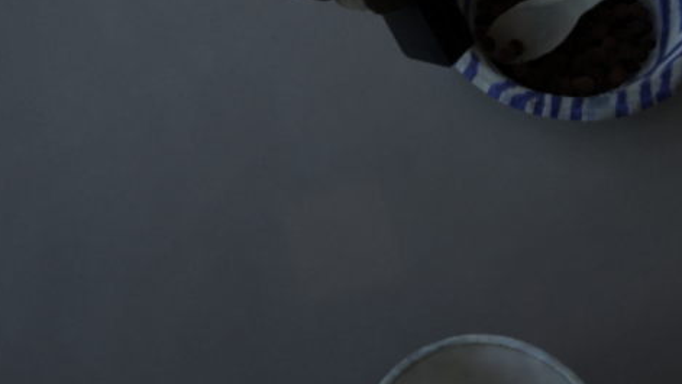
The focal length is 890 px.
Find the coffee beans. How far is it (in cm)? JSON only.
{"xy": [632, 25], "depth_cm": 49.0}
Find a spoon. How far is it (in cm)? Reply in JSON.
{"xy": [526, 34], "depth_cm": 49.2}
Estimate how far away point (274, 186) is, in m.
0.474
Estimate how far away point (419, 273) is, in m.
0.444
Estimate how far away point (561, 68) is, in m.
0.482
